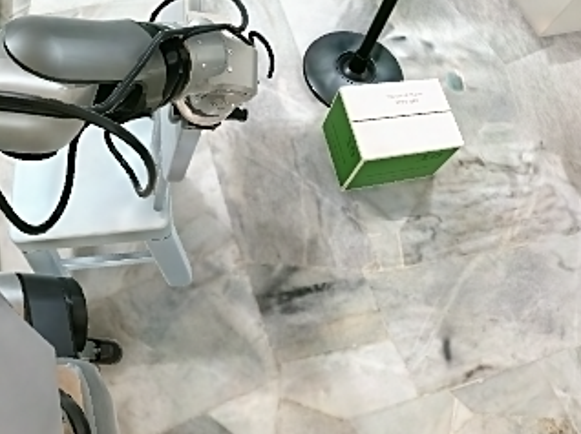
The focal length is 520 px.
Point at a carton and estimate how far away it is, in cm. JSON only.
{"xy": [369, 124], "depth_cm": 120.0}
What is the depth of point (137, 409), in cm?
99.4
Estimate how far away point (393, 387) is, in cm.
115.5
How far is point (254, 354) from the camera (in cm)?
110.9
